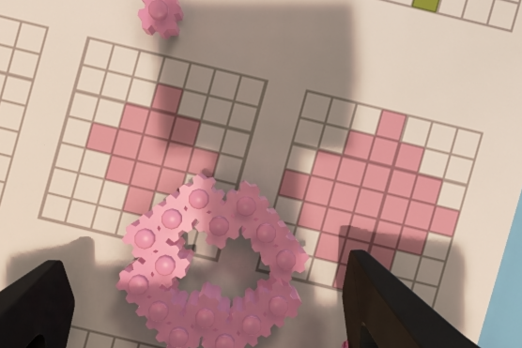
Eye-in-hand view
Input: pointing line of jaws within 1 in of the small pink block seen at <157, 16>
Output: no
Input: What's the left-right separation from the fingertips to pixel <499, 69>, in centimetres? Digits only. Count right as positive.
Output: +6.9
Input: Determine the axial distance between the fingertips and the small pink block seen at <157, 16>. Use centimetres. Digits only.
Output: 3.4
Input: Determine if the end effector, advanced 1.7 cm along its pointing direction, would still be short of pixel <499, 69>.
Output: yes
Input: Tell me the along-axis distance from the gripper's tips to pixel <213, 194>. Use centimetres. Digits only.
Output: 1.1
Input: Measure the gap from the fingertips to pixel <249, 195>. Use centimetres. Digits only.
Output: 2.0
